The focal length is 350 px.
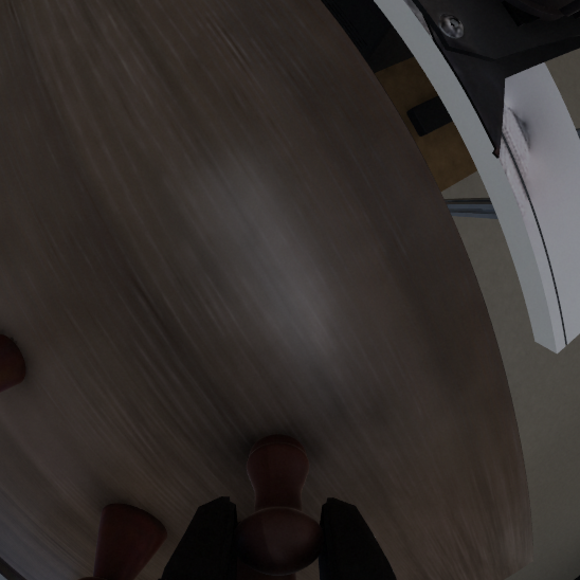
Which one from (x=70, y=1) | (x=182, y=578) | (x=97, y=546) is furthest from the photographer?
(x=97, y=546)

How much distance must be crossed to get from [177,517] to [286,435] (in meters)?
0.080

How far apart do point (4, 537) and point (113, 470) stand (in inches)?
6.96

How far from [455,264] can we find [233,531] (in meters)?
0.119

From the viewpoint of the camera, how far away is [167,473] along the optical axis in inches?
5.33

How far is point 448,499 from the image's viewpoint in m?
0.149

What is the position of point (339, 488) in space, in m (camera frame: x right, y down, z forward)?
(0.024, 0.092, 0.141)

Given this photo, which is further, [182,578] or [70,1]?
[70,1]

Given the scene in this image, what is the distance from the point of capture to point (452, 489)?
5.82 inches

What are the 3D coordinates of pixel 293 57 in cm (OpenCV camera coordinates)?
(0.2, -8.0, 10.0)

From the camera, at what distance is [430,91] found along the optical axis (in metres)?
0.602

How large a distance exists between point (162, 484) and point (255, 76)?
17.5cm

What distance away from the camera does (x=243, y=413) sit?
0.129 metres

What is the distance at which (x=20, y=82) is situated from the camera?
93mm

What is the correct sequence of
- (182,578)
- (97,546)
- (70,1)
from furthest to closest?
(97,546)
(70,1)
(182,578)

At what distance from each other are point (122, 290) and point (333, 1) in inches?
22.56

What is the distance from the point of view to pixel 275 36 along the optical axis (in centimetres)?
9.8

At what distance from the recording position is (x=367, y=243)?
0.117 meters

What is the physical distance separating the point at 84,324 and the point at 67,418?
51mm

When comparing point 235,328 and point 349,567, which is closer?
point 349,567

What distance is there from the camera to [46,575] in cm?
16.5

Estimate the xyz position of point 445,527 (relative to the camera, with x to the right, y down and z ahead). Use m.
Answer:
(0.093, 0.140, 0.156)
